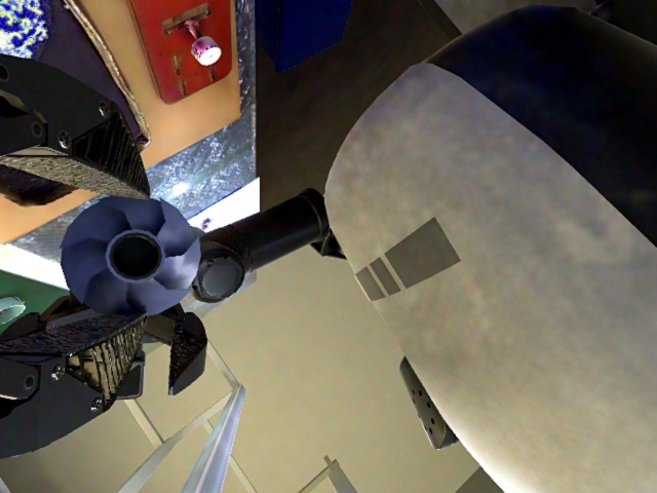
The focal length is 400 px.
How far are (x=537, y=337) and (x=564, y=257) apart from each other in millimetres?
38

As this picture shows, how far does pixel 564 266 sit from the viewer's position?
16.0 cm

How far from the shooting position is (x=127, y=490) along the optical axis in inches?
56.26

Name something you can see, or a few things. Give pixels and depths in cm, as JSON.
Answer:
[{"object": "blue-grey fan rotor", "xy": [127, 262], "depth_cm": 18.3}, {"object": "red slotted plate", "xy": [188, 37], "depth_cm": 42.5}]

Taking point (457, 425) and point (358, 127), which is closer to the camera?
point (358, 127)

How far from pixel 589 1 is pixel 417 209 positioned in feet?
0.765

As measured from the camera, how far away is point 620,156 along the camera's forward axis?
0.511ft

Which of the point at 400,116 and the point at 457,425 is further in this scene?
the point at 457,425

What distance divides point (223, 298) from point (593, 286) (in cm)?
43.3

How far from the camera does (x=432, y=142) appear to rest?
7.33 inches

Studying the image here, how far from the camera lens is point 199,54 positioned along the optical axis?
1.304ft

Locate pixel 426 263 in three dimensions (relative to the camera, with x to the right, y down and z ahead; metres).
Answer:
(0.050, 0.009, 0.206)

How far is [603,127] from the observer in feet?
0.523

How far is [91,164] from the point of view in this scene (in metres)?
0.129

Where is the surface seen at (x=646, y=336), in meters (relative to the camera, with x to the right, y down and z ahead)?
(0.117, 0.033, 0.148)

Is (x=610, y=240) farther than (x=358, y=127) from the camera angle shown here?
No

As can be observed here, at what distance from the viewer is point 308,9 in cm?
147.7

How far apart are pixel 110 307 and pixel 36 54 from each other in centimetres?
26.9
